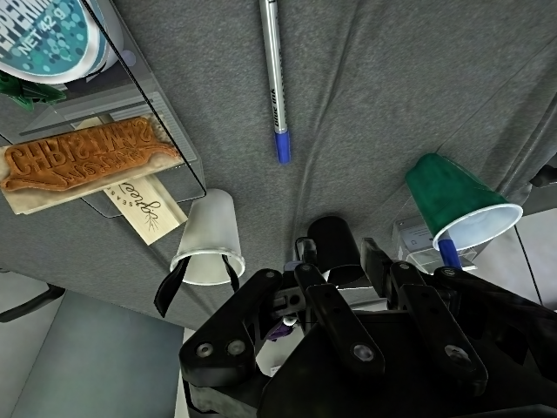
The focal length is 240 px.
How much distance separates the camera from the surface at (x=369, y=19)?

Approximately 214 mm.

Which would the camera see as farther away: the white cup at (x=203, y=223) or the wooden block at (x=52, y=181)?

The white cup, it's more distant.

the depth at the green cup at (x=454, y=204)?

284 mm or so.

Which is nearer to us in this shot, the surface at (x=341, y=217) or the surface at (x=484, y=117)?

Looks like the surface at (x=484, y=117).

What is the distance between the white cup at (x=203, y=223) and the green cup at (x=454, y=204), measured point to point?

It's about 304 mm.

